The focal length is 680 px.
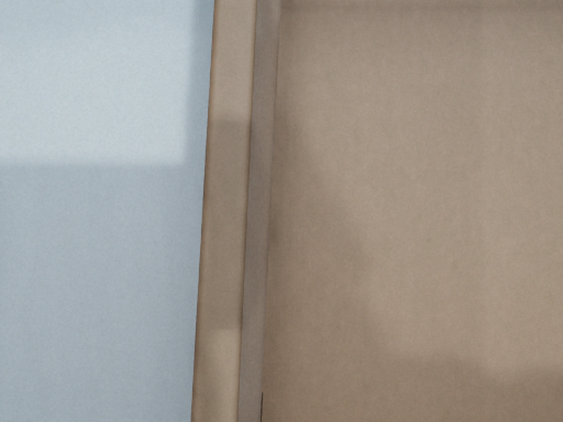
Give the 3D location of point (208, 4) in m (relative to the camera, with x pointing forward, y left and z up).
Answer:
(0.156, 0.017, 0.047)

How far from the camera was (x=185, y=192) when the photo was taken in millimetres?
151

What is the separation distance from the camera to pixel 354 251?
14.5cm

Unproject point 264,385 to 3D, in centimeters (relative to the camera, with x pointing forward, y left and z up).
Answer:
(14.1, 0.4, -3.6)

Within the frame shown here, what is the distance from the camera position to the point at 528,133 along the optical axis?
147 mm

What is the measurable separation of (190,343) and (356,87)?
67 mm

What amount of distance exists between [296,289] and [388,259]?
0.81 inches

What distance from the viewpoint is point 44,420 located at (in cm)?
14.5

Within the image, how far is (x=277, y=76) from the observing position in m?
0.15

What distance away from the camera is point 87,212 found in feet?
0.49

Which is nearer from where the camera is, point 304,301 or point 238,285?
point 238,285

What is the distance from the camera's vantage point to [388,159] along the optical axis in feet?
0.48

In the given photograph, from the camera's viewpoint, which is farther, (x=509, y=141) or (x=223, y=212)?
(x=509, y=141)

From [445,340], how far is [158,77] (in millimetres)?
85

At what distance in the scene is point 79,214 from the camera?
0.15 m

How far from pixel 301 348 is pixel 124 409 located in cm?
4.0

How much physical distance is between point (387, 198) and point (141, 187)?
5.4cm

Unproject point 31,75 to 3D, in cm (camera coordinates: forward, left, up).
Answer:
(15.5, 5.7, 3.1)

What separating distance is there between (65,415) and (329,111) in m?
0.09

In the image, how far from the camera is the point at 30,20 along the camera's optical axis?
0.514 feet

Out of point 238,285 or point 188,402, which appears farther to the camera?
point 188,402
